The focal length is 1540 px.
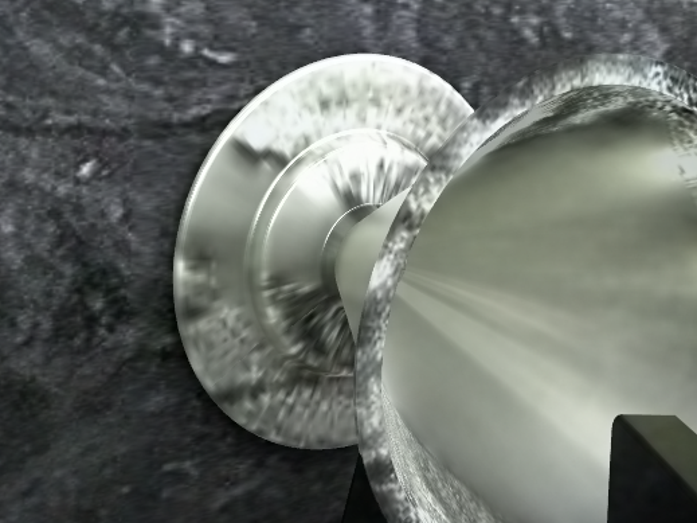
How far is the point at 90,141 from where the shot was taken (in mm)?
329

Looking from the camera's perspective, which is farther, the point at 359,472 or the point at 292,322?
the point at 292,322

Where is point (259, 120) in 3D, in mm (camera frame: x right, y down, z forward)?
(-20, -32, 347)

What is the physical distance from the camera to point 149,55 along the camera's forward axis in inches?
13.11

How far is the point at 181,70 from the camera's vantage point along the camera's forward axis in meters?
0.34

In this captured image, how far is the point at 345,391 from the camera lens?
375 millimetres

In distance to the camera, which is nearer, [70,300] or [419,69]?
[70,300]

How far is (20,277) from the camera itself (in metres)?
0.33

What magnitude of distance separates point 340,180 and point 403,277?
2.8cm

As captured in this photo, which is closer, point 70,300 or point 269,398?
point 70,300

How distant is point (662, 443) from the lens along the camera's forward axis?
16.2 centimetres

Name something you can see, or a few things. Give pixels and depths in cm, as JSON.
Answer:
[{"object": "coffee dripper cone", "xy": [634, 276], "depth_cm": 34.3}]

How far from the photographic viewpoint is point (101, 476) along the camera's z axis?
34.6cm

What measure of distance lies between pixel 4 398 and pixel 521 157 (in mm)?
121

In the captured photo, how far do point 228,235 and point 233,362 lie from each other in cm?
3.0

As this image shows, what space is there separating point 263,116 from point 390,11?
1.74 inches

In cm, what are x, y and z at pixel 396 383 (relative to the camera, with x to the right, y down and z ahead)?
(1.0, 2.6, 33.4)

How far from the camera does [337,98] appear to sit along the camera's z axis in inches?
14.10
